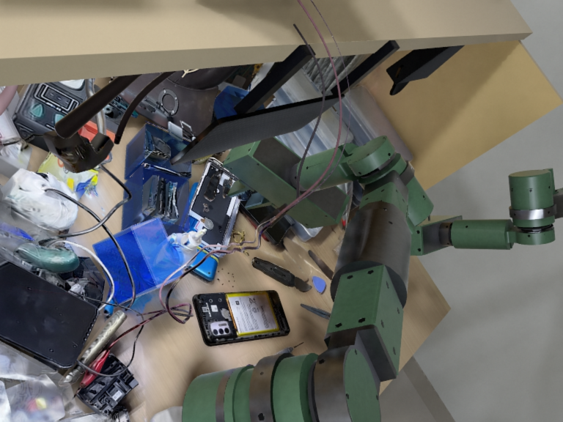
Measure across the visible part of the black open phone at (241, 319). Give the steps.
True span ≈ 7.4 cm
Edge pixels: (238, 292), (244, 341)
Span in pixels = √((244 − 238)² + (341 − 292)²) = 49 px
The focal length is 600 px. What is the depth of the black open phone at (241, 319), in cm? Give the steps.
Depth = focal length × true span ÷ span in pixels = 600 × 7.4 ÷ 49 = 90.6 cm
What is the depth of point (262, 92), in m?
0.453
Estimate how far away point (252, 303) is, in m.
0.887
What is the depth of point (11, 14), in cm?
25.4
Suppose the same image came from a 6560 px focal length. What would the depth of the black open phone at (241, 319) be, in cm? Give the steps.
Depth = focal length × true span ÷ span in pixels = 6560 × 7.4 ÷ 49 = 990.7 cm
